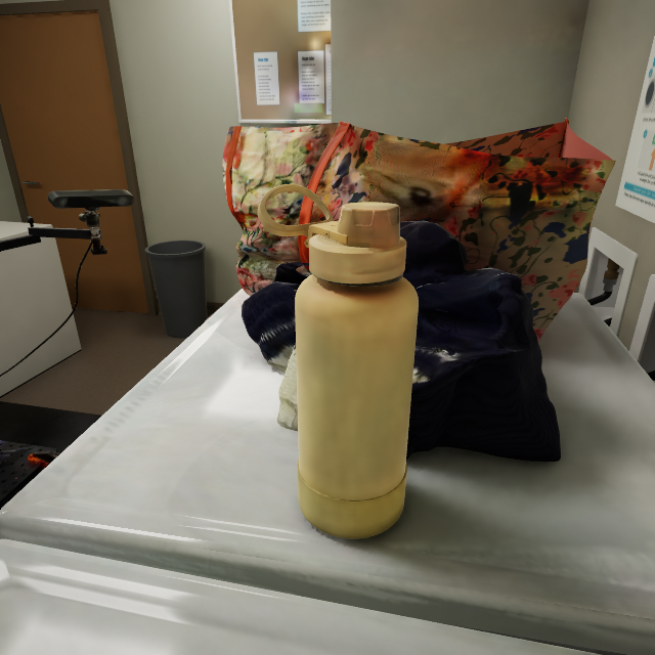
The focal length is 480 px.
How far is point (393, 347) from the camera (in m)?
0.33
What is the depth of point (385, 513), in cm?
38.4
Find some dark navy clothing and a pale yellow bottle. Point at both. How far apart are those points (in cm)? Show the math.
Dark navy clothing: at (453, 378), depth ~ 43.2 cm
Pale yellow bottle: at (348, 351), depth ~ 32.4 cm
Offset across the image ~ 10.3 cm
Depth offset = 43.2 - 32.4 = 10.8 cm
Total distance = sqrt(offset across the image**2 + depth offset**2) = sqrt(10.3**2 + 10.8**2) = 14.9 cm
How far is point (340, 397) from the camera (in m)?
0.34
